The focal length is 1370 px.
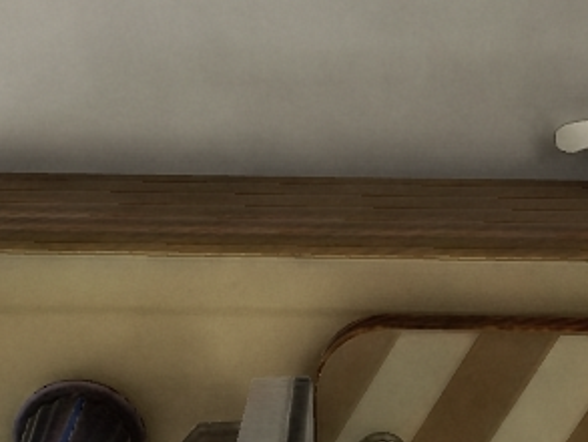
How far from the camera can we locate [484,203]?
175 mm

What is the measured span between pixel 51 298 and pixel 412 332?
43 mm

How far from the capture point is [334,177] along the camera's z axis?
186 millimetres

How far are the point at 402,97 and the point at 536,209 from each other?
25 mm

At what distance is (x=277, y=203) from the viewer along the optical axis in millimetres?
176

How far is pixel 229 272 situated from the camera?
0.528ft

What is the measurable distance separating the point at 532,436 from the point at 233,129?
0.194 ft

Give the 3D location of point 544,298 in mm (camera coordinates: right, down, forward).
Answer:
(29, 9, 159)

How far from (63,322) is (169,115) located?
0.036m

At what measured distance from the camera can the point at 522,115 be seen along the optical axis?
18.4 cm

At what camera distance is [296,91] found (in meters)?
0.185

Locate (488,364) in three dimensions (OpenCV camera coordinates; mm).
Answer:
(23, 17, 158)

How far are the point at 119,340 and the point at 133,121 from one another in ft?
0.118

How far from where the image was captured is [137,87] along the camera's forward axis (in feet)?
0.611

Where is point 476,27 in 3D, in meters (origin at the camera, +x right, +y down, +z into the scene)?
(0.024, -0.026, 0.180)

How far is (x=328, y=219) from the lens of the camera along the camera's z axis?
171 millimetres

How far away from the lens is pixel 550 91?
183 millimetres
